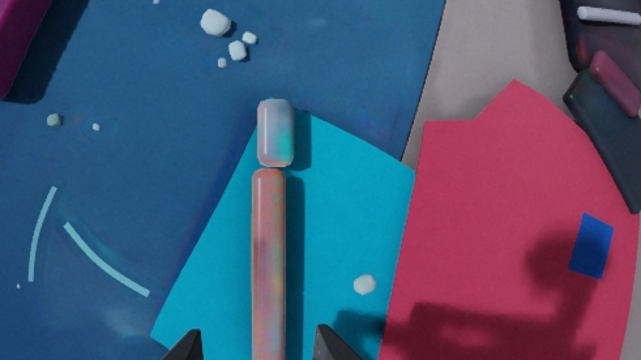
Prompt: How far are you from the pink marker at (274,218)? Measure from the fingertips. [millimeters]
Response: Estimated at 64 mm.

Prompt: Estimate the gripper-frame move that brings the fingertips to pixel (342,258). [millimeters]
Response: The hand-frame displacement from the fingertips to pixel (342,258) is 38 mm right, 14 mm down and 69 mm forward.

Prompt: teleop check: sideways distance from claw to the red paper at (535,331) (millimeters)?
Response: It's 151 mm right.

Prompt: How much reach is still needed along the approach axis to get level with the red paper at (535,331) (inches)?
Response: Approximately 1.9 in.

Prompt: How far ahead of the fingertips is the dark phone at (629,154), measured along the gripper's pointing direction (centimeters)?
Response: About 8.4 cm, forward only.

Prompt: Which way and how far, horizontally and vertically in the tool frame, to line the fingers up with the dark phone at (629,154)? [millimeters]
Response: It's 226 mm right and 38 mm up in the gripper's frame.

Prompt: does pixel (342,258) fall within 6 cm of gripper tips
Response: nope

